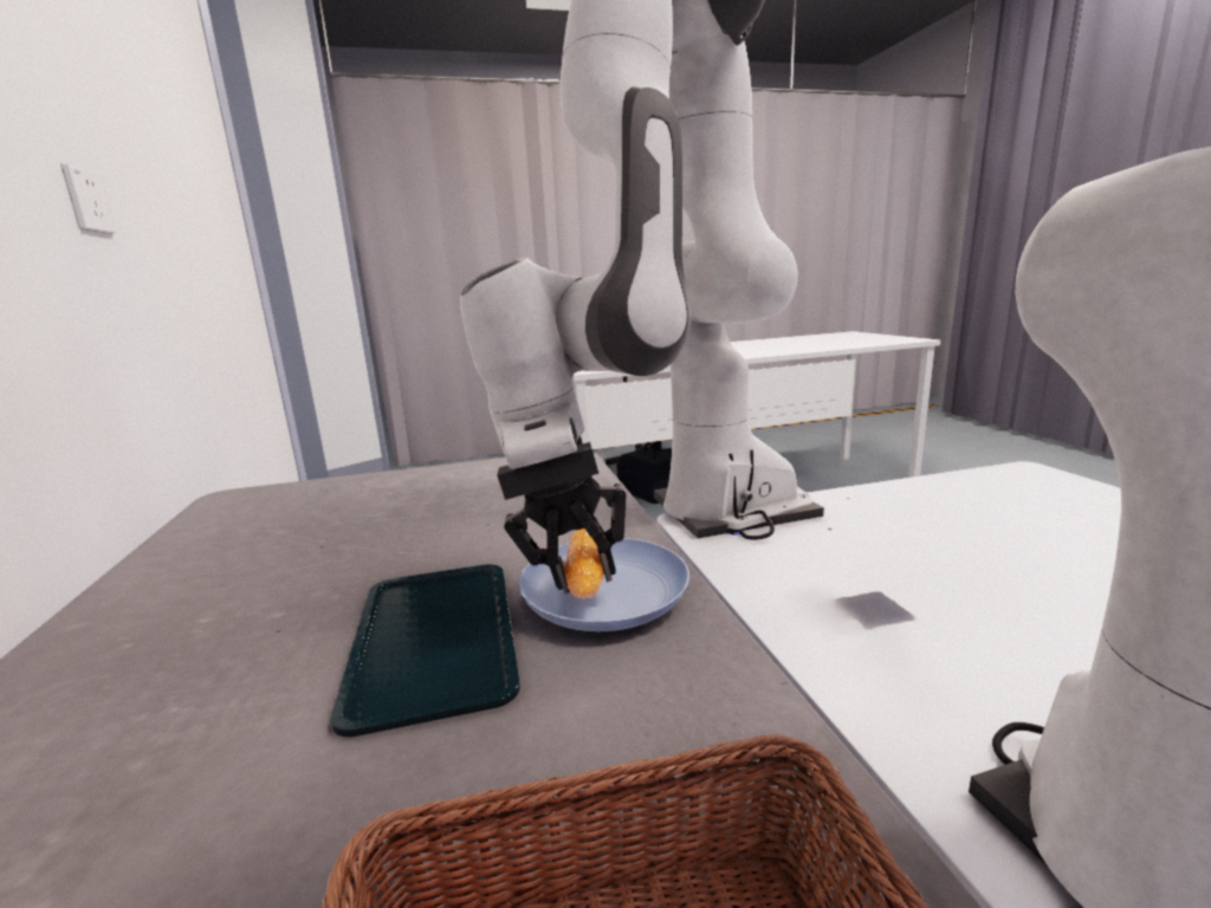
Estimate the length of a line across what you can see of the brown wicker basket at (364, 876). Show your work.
True size ~ 28.3 cm
Edge pixels: (371, 821), (870, 821)
Apparent size = 870 - 371 = 499 px
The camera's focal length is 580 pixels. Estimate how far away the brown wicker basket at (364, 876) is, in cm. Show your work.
Depth = focal length * true size / apparent size = 580 * 28.3 / 499 = 32.9 cm
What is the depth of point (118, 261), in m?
0.938
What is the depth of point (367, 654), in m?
0.591
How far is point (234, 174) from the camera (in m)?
1.504
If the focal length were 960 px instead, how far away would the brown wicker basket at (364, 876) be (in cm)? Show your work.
Depth = focal length * true size / apparent size = 960 * 28.3 / 499 = 54.4 cm
